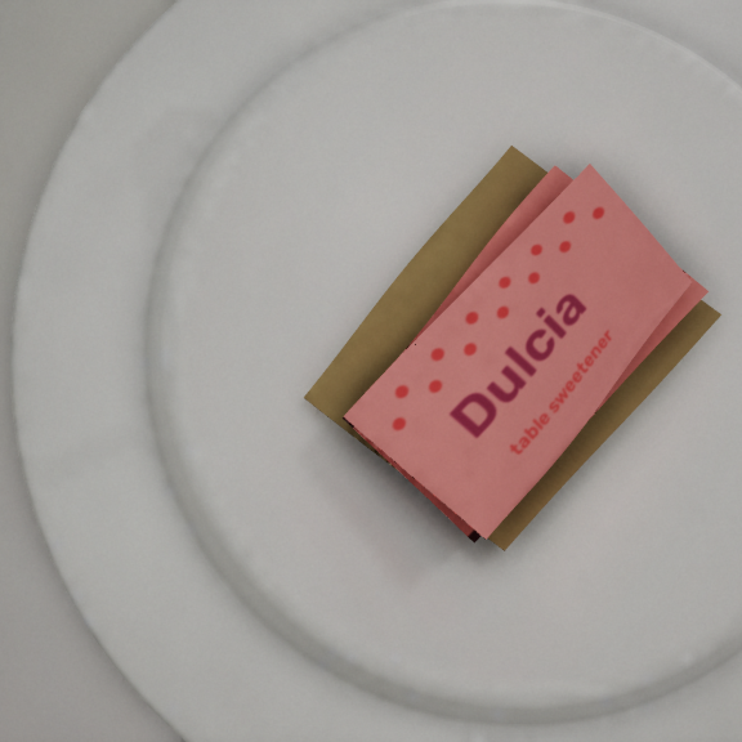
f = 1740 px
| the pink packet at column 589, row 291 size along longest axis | 2.4 in |
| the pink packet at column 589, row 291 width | 1.2 in |
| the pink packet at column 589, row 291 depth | 12.2 in |
